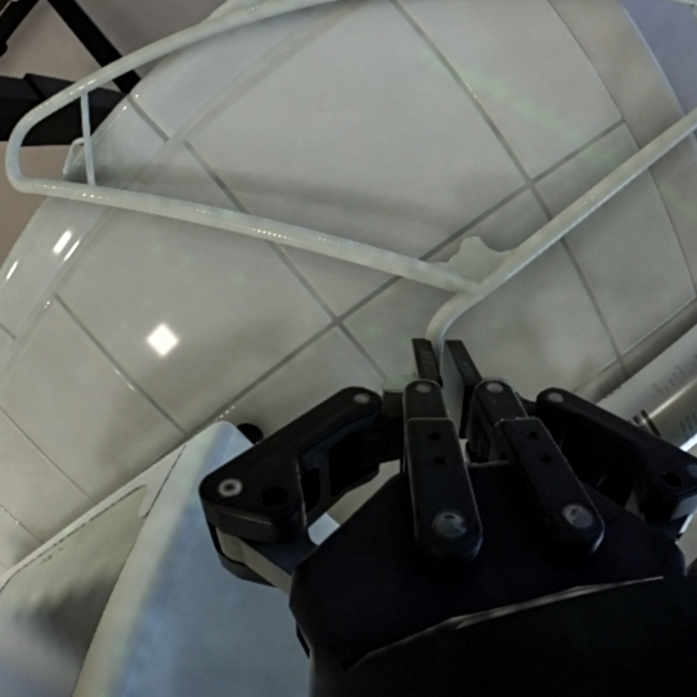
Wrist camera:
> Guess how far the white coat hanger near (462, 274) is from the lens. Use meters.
0.159 m, roughly.
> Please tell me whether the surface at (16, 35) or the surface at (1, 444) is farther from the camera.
The surface at (16, 35), it's more distant.
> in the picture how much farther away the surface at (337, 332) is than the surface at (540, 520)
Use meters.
About 0.133 m.
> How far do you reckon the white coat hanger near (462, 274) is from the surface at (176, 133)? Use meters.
About 0.140 m.
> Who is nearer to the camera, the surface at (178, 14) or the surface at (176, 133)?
That would be the surface at (176, 133).
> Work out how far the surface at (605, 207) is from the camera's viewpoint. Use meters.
About 0.179 m.
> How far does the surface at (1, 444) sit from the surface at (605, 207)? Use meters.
The distance is about 0.412 m.
